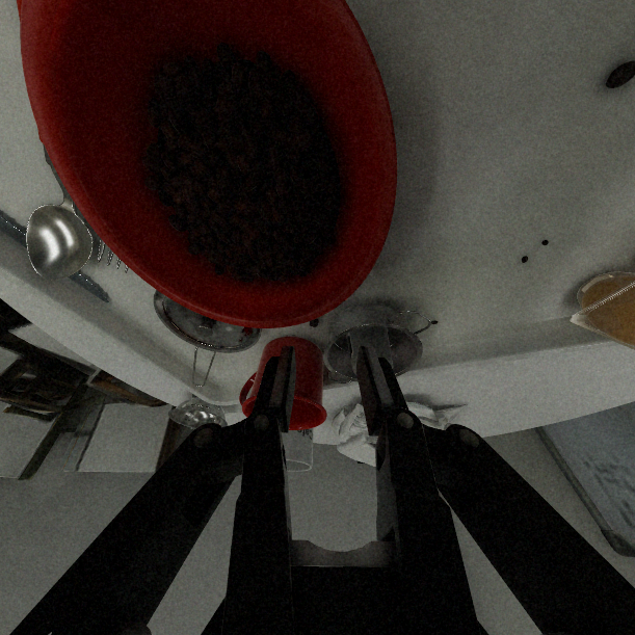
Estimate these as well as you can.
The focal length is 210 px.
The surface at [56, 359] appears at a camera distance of 35.6 in.
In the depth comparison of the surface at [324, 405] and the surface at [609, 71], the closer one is the surface at [609, 71].
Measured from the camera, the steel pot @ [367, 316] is 7.6 in away.
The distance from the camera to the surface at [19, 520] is 32.8 in.
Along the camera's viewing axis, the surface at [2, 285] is 8.7 in out.
